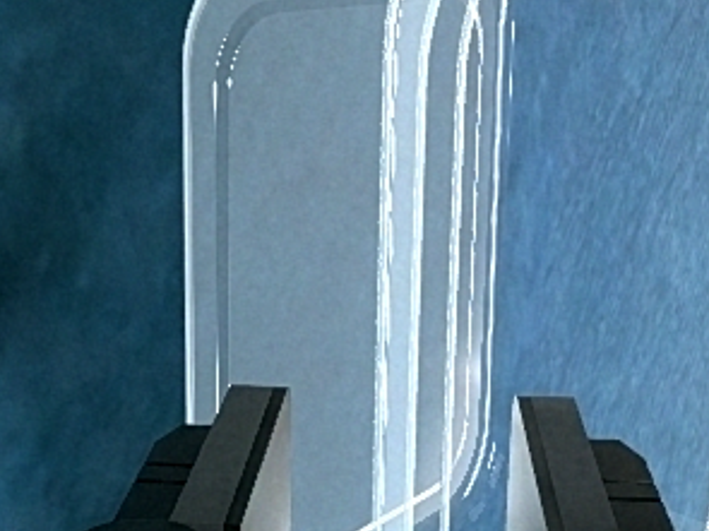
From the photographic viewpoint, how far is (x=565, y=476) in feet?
0.434

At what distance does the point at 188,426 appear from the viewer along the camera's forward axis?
0.500 ft

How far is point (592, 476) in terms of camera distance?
132 mm

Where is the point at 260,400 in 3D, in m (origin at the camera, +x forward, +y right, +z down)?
(0.150, -0.010, 0.015)

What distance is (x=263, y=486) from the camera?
13.6 cm

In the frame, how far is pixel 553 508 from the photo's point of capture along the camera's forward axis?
4.95 inches

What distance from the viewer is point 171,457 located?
0.474 feet

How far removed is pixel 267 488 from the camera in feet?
0.459

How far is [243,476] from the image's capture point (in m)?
0.131

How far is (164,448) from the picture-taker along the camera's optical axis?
14.7 cm
